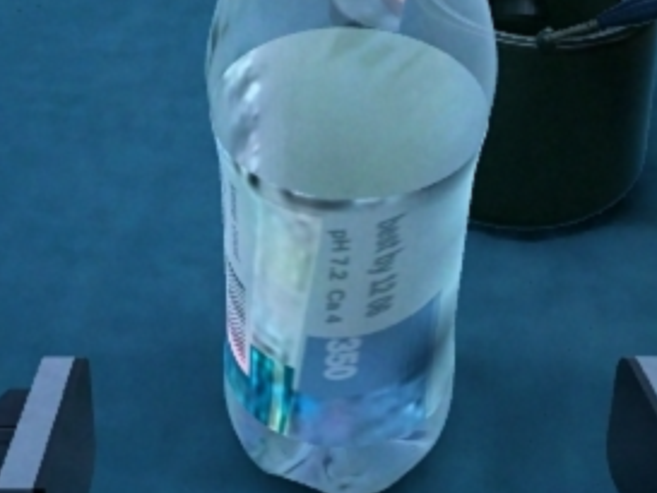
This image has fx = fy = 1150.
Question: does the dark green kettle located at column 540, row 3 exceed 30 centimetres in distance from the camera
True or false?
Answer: true

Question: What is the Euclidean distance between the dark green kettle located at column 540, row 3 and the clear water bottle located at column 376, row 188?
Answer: approx. 20.2 centimetres

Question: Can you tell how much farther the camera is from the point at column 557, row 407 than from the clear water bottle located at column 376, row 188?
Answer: approx. 10.5 centimetres

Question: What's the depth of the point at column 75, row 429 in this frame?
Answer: approx. 17.2 centimetres

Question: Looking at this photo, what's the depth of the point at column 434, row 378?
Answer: approx. 27.5 centimetres

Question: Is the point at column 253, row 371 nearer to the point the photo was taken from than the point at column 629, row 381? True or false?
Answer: false

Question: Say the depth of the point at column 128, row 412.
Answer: approx. 31.8 centimetres

